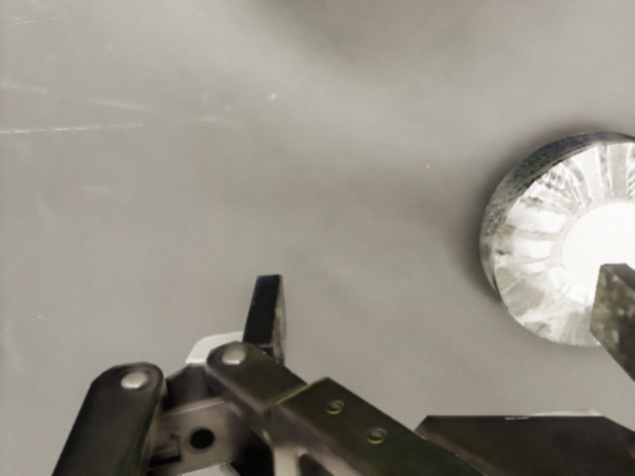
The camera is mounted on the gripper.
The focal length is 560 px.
Operator: Which one is farther, camera-wise: the surface at <495, 6> or the surface at <304, 299>? Answer in a sentence.
Robot: Of the surface at <495, 6> and the surface at <304, 299>, the one sitting further away is the surface at <304, 299>.
Operator: how far away is the surface at <10, 180> from the camera in this shot
Answer in a sentence.
Robot: The distance between the lens and the surface at <10, 180> is 191 millimeters.
Operator: Let me know the depth of the surface at <529, 328>. Answer in a sentence.
Robot: Measured from the camera, the surface at <529, 328> is 190 millimeters away.
Operator: distance from camera to the surface at <526, 215>? Answer in a sentence.
Robot: In this image, the depth of the surface at <526, 215> is roughly 175 millimeters.
